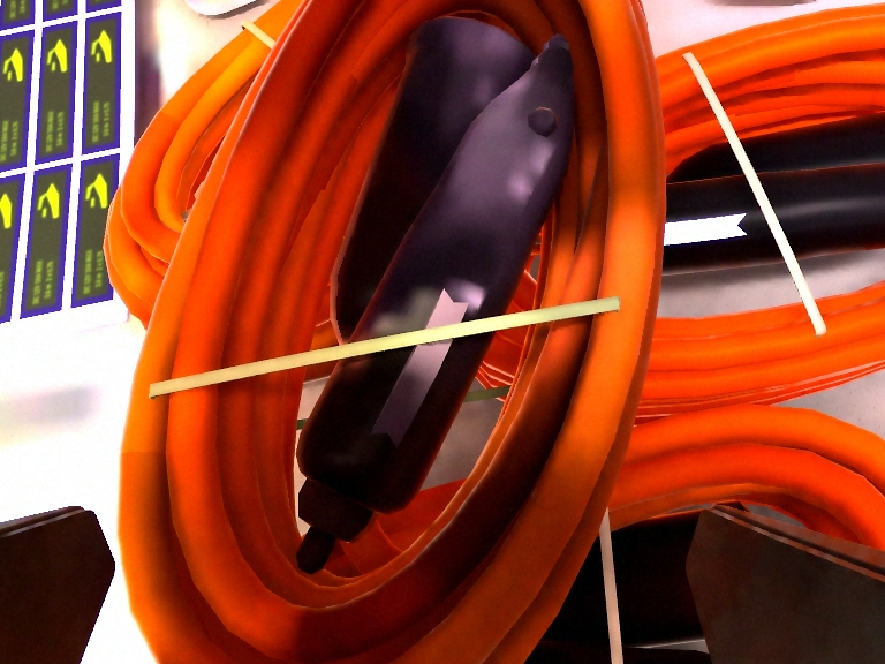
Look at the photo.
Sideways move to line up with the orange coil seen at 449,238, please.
0.6 cm to the right
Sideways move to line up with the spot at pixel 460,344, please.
0.8 cm to the right
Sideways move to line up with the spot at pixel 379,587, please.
0.4 cm to the left
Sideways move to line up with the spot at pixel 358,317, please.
0.9 cm to the left
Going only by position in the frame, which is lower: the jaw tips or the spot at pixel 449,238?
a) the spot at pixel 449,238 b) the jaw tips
b
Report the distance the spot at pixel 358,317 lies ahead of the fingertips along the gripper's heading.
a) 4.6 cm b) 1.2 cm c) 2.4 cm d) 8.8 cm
a
